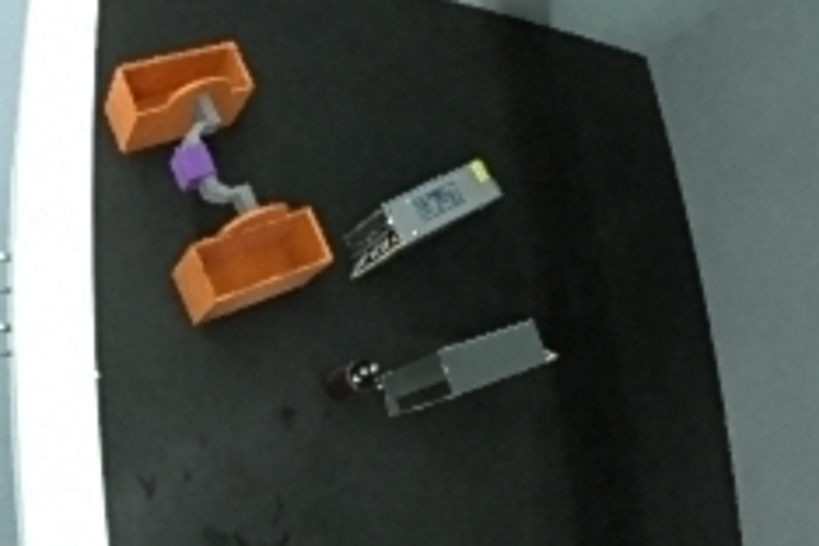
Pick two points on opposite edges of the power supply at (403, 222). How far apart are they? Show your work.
Real size ≈ 14.4 cm
Edges: (350, 251), (489, 177)
Size in pixels = √((489 - 350)² + (251 - 177)²) = 157 px
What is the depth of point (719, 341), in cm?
94.3
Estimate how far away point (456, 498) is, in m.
0.737
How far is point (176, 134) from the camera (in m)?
0.672
